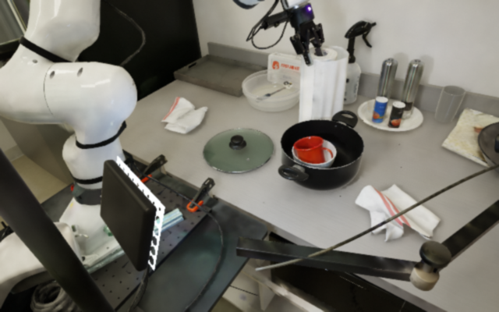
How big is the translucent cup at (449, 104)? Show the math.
Actual span ~ 13.4 cm
Edges: (444, 123), (455, 85)
Apparent span = sqrt((455 - 444)**2 + (123 - 85)**2) = 40 px
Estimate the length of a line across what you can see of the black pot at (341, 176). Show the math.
Actual span ~ 25.5 cm
Edges: (281, 164), (364, 143)
Apparent span = sqrt((364 - 281)**2 + (164 - 143)**2) = 86 px
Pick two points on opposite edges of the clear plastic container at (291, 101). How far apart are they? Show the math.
Actual span ~ 20.2 cm
Edges: (247, 100), (297, 103)
Apparent span = sqrt((297 - 247)**2 + (103 - 100)**2) = 50 px
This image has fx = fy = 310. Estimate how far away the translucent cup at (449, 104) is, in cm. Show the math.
Depth = focal length * actual span / apparent span = 310 * 13.4 / 40 = 103.8 cm
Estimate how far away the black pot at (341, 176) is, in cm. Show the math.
Depth = focal length * actual span / apparent span = 310 * 25.5 / 86 = 91.9 cm
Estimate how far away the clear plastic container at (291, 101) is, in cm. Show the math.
Depth = focal length * actual span / apparent span = 310 * 20.2 / 50 = 125.2 cm
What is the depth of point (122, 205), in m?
0.353
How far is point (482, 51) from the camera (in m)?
1.018
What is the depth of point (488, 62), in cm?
102.4
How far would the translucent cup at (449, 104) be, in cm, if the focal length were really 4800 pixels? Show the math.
Depth = focal length * actual span / apparent span = 4800 * 13.4 / 40 = 1608.0 cm
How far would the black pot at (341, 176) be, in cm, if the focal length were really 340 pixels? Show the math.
Depth = focal length * actual span / apparent span = 340 * 25.5 / 86 = 100.8 cm
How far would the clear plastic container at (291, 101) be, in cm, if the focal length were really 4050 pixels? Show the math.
Depth = focal length * actual span / apparent span = 4050 * 20.2 / 50 = 1636.2 cm
